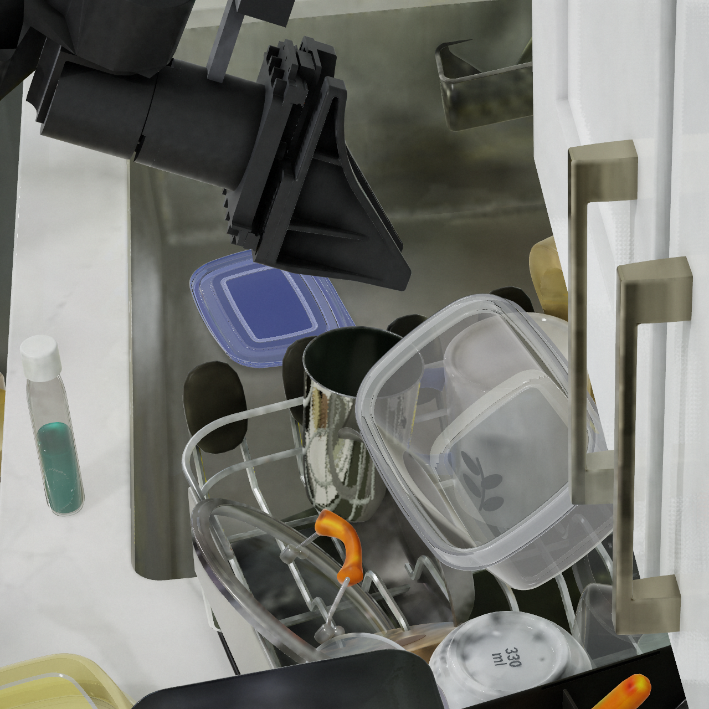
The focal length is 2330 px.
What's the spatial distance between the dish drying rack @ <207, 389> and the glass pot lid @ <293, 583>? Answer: 0.18m
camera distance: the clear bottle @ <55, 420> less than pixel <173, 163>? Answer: no
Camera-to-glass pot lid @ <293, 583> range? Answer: 1.21m
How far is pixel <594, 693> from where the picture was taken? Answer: 1.11m
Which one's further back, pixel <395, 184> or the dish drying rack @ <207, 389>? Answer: pixel <395, 184>
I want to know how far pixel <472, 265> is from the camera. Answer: 2.06m
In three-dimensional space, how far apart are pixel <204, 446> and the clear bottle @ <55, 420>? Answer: 0.11m
